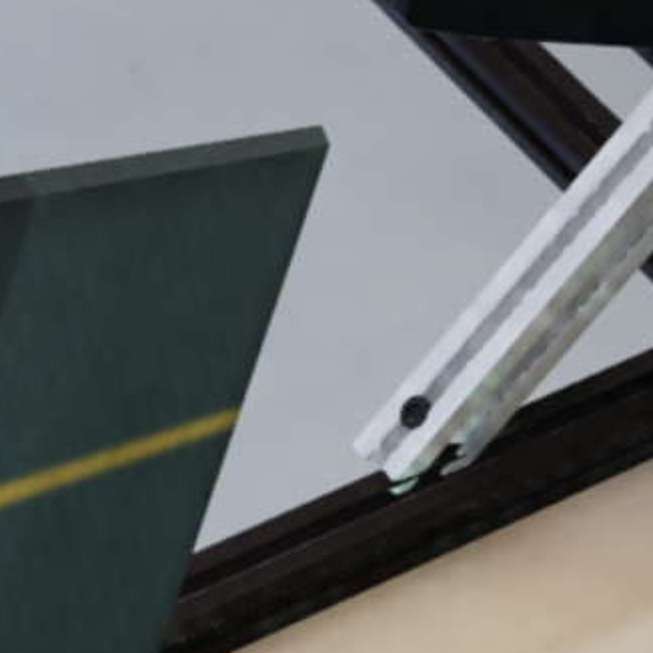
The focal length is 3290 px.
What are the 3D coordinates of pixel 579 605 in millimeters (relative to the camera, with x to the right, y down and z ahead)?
(65, 72, 842)

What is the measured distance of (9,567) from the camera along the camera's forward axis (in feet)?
0.963

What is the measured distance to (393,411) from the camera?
2.817 feet

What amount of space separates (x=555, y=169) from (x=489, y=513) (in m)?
0.141

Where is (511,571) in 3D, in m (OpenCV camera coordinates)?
(0.048, 0.064, 0.852)

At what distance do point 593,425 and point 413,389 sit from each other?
0.049 meters

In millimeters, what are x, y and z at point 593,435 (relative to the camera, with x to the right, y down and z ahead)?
(70, 29, 861)

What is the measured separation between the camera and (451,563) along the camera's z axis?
855mm

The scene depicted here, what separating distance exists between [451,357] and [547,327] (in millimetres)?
26

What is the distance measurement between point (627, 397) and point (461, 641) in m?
0.088

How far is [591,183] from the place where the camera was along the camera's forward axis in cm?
84.0

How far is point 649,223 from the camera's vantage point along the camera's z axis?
84.3 cm

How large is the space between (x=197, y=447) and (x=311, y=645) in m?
0.519

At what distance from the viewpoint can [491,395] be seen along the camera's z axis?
0.857 metres

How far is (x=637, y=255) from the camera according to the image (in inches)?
33.20

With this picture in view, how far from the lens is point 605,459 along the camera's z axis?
0.871m

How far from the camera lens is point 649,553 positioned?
0.854 m
